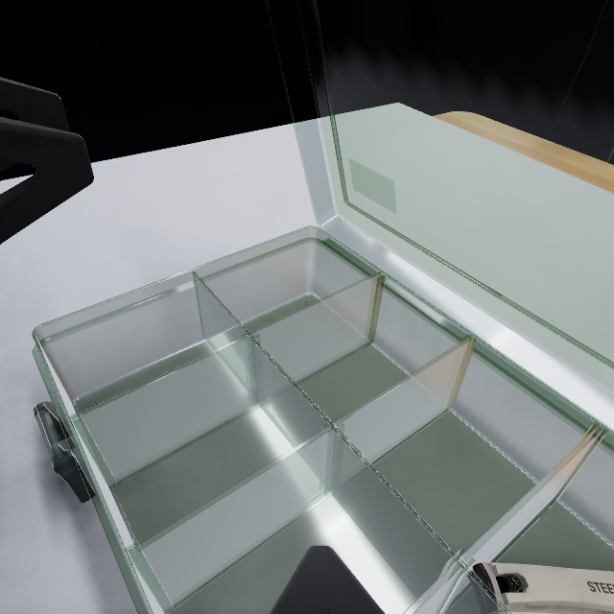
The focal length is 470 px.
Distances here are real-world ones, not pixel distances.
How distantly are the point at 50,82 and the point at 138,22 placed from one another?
240 mm

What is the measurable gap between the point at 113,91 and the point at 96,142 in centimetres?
14.1

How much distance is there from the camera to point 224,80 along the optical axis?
1.22 meters

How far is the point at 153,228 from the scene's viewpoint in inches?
11.91

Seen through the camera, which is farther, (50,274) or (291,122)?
(291,122)

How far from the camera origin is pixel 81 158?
14.0 cm

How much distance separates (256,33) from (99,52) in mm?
399

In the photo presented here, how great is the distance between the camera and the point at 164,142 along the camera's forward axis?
1.26 m

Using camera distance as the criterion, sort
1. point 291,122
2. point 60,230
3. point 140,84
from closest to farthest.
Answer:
point 60,230, point 140,84, point 291,122

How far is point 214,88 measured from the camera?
3.984 ft

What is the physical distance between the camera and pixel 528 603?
11.3cm

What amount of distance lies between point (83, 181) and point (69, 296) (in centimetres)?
12.5

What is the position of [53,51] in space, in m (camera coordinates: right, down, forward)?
(-0.550, -0.555, 1.014)

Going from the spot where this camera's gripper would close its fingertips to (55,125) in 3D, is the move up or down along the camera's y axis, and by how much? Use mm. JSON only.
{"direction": "up", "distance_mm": 119}

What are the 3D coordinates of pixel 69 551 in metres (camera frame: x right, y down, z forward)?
(-0.077, 0.079, 0.151)

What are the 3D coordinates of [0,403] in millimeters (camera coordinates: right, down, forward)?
(-128, 40, 195)

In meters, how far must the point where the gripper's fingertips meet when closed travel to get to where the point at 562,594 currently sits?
0.07

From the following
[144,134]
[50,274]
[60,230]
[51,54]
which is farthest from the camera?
[144,134]

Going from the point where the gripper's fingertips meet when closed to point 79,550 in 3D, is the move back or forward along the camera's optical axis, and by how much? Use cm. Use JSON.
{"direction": "forward", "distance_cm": 6.1}

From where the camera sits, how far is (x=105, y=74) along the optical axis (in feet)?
3.63

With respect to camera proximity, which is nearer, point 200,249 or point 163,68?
point 200,249

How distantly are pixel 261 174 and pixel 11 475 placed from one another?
267 mm

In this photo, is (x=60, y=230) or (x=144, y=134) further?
(x=144, y=134)

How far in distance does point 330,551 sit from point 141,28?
4.139 feet

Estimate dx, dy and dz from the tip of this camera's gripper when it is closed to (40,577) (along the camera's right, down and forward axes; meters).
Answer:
(-0.085, 0.032, 0.055)

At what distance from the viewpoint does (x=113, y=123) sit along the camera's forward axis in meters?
1.20

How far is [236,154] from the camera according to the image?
0.39 metres
